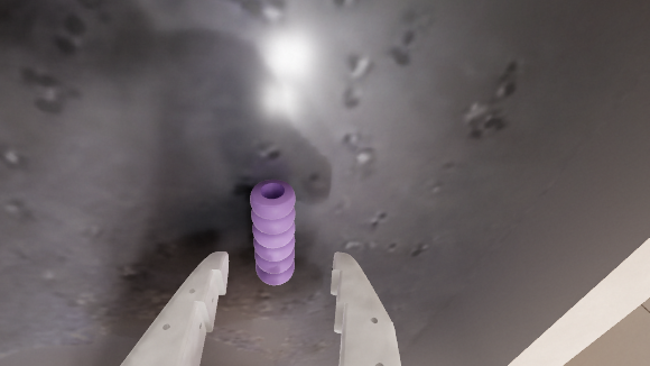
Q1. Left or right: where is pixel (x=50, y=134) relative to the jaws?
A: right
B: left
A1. B

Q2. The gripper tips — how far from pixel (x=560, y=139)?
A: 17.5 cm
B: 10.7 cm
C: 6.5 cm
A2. B

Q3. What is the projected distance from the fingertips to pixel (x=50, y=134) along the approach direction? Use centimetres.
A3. 1.0 cm

